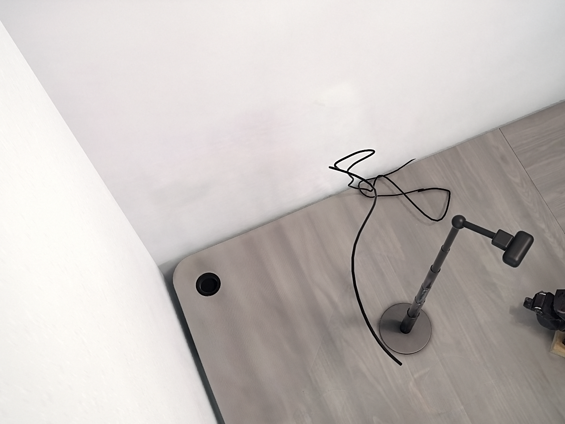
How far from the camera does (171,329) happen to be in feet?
4.80

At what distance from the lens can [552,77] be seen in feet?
5.75

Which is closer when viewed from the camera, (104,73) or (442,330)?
(104,73)

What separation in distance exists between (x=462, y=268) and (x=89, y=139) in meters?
0.96

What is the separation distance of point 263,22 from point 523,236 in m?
0.50

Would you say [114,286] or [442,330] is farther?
[442,330]

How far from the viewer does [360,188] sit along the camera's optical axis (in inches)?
68.77

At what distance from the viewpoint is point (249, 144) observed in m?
1.43

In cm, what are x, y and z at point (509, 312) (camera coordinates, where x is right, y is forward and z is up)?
(52.6, 169.7, -23.3)

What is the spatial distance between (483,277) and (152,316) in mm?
855

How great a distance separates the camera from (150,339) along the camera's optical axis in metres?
1.08

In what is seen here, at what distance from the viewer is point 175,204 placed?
153.0 cm

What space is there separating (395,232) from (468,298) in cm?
23.2

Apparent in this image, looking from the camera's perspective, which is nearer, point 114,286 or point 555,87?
point 114,286

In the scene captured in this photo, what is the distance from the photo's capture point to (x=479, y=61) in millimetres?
1522

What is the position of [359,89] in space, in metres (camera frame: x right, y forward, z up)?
(0.149, 1.417, 0.237)

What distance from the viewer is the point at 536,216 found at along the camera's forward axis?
5.854ft

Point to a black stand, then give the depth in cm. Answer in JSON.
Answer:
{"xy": [404, 323], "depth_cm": 161.6}
